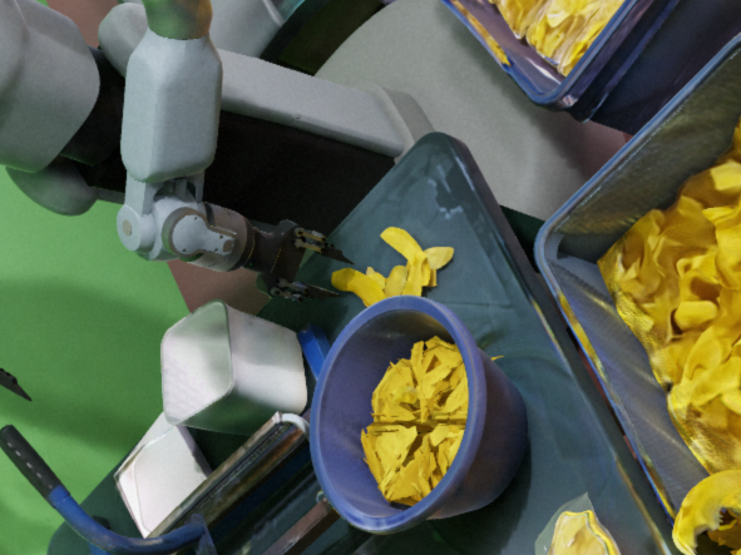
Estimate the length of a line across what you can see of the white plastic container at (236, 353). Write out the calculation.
Real size ≈ 17.6 cm
Edge pixels: (162, 367), (303, 367)
Apparent size = 303 - 162 = 141 px
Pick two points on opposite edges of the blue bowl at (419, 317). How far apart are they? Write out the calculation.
Real size ≈ 25.7 cm
Edge pixels: (336, 340), (476, 509)
Apparent size = √((476 - 336)² + (509 - 340)²) = 219 px
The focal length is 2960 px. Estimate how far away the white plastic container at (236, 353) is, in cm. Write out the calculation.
Distance = focal length · real size / apparent size = 2960 · 17.6 / 141 = 369.5 cm
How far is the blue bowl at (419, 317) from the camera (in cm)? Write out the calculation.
Distance = focal length · real size / apparent size = 2960 · 25.7 / 219 = 347.4 cm
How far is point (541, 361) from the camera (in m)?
3.398
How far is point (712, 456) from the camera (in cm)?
333.7
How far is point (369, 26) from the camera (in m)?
4.391
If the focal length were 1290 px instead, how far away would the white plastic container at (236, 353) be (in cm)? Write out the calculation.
Distance = focal length · real size / apparent size = 1290 · 17.6 / 141 = 161.0 cm
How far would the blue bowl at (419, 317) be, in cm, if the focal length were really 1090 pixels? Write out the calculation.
Distance = focal length · real size / apparent size = 1090 · 25.7 / 219 = 127.9 cm
